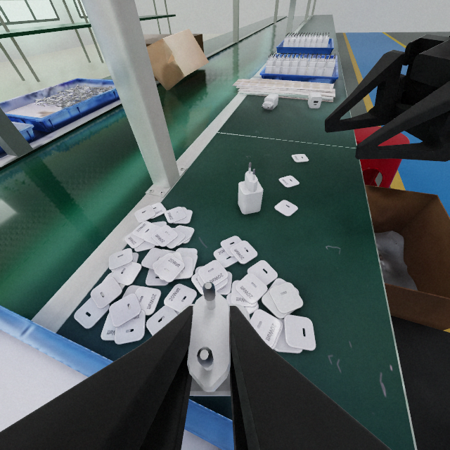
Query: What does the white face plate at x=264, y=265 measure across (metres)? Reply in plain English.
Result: I'd put it at 0.031 m.
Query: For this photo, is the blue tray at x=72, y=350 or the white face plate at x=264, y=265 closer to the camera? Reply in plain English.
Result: I'd say the blue tray.
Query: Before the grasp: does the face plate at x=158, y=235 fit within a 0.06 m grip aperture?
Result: yes
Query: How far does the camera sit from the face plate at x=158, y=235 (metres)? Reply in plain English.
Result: Somewhere near 0.294 m.
